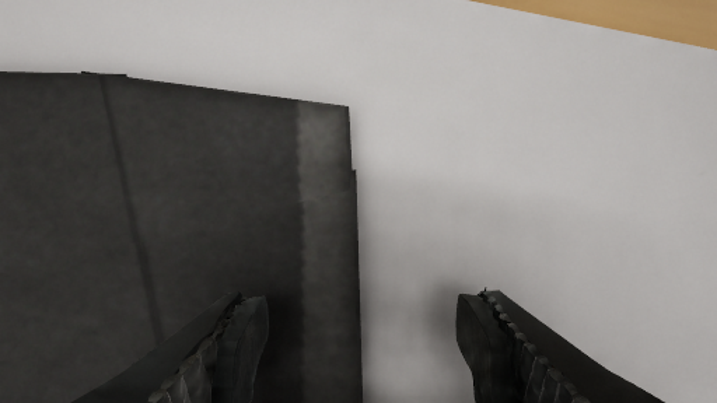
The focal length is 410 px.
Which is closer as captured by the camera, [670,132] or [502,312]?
[502,312]

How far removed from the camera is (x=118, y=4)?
119 millimetres

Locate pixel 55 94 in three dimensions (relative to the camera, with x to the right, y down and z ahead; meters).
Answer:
(-0.085, -0.030, 0.114)

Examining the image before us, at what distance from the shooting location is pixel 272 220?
0.112 meters

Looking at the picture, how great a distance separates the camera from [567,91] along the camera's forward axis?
4.61 inches

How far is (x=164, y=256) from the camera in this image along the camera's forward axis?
11.2 cm

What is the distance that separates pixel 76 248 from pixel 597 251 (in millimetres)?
146

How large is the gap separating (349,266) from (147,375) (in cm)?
5.8

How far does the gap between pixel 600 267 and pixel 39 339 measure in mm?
158

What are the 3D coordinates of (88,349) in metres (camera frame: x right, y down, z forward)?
(-0.074, 0.041, 0.111)

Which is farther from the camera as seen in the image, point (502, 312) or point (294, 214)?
point (294, 214)

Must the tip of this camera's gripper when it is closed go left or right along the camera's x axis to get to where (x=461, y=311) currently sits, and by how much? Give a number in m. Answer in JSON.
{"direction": "right", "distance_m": 0.023}

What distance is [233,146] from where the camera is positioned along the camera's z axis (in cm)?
11.3

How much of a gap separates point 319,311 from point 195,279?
0.116ft

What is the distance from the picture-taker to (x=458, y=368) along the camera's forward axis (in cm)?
11.5

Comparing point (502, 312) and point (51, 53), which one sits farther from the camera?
point (51, 53)

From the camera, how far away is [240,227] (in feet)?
0.367

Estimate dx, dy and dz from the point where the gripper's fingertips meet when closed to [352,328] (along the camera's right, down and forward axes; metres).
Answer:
(-0.002, 0.007, 0.014)

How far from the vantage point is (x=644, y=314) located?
0.378 feet

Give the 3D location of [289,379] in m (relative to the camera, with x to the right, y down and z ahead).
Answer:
(-0.019, 0.049, 0.111)

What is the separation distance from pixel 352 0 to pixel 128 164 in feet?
0.259

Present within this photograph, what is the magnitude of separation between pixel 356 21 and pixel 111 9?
72mm

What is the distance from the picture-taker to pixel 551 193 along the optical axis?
0.382ft

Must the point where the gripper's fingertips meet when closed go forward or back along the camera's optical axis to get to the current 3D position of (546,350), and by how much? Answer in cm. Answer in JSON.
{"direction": "back", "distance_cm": 3.1}

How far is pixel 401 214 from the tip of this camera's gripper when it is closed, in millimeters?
33
